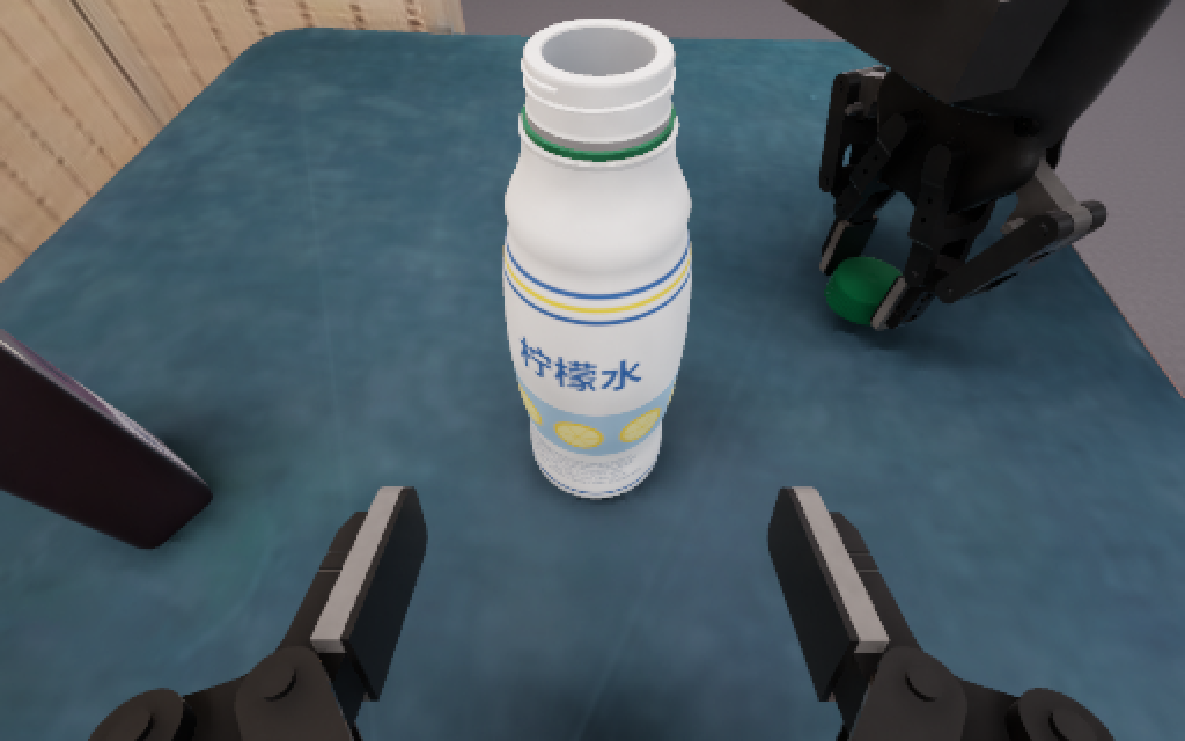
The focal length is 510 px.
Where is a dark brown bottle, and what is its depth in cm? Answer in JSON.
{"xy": [61, 441], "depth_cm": 18.3}
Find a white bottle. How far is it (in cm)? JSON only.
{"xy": [589, 130], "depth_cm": 11.3}
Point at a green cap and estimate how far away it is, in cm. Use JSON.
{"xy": [857, 276], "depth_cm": 29.8}
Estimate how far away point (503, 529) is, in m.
0.244
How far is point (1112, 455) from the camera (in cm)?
26.6
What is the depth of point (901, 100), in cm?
23.3
